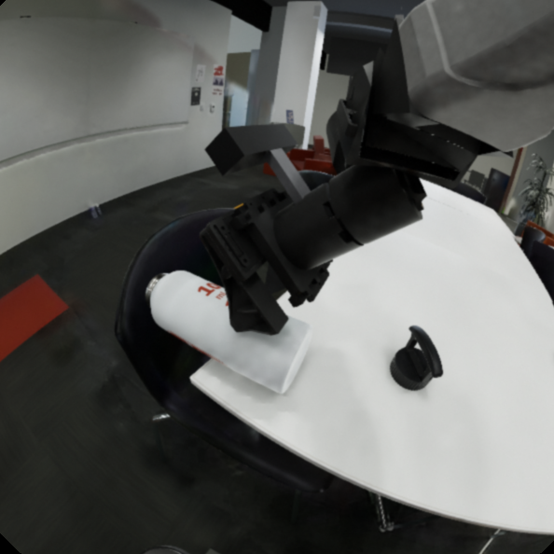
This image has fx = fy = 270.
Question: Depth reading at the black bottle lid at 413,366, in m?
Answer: 0.331 metres

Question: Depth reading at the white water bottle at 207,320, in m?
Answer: 0.296 metres

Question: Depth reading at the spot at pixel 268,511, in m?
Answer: 0.649 metres

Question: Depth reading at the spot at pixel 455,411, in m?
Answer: 0.287 metres

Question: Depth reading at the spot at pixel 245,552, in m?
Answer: 0.513 metres

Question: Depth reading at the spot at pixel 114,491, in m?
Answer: 0.590 metres

